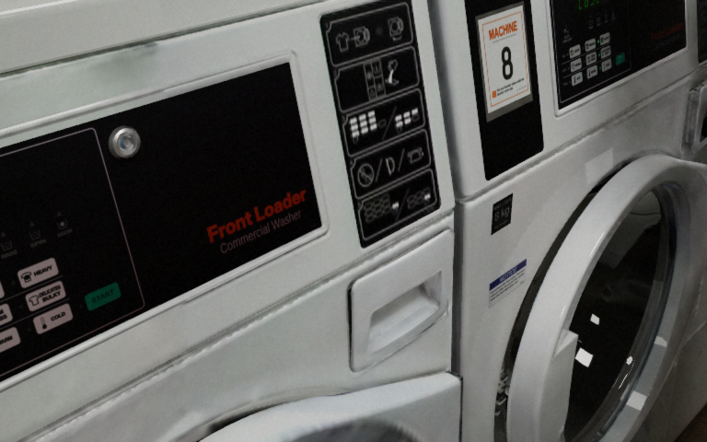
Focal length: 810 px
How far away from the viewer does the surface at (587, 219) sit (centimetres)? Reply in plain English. 96.5 cm, roughly.
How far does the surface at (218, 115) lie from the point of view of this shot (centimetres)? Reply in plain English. About 56.8 cm.
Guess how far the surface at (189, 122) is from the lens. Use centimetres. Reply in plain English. Somewhere near 55.3 cm.
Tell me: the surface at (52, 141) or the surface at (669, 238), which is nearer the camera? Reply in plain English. Closer: the surface at (52, 141)
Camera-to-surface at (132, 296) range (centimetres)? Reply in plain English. Maybe 53.7 cm.
